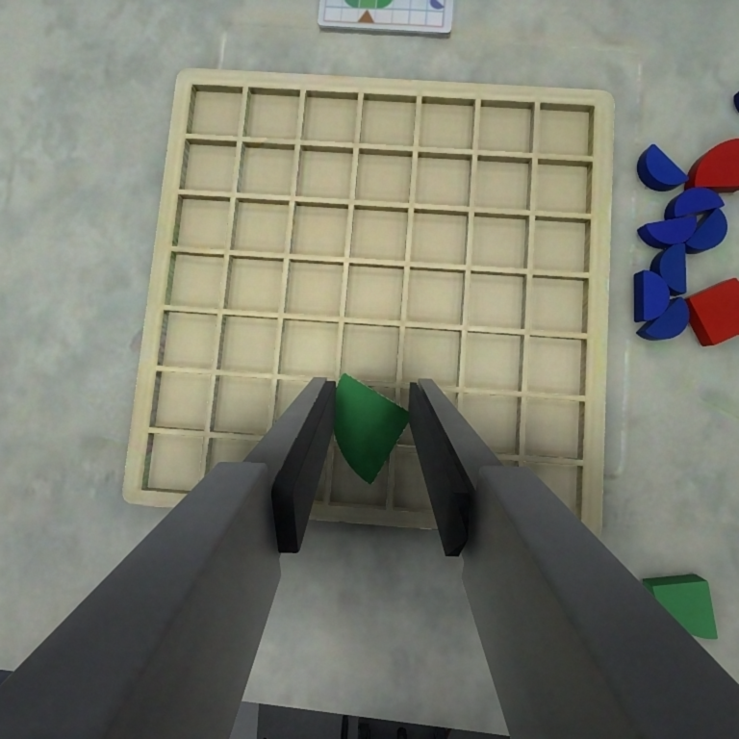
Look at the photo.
I need to point straight at the red square. How much left/right, how much up/down? Reply in plain English. Answer: The lateral and vertical move bringing the gripper in line with the red square is 6.3 inches right and 0.7 inches up.
I need to point straight at the blue half disc seen at 670,267. How much left/right, how much up/down? Reply in plain English. Answer: The lateral and vertical move bringing the gripper in line with the blue half disc seen at 670,267 is 5.6 inches right and 1.7 inches up.
Along the approach direction, how far must the gripper still advance to reach the red square? Reply in plain English. Answer: Measured along the approach axis, the fingertips are short of the red square by 2.0 inches.
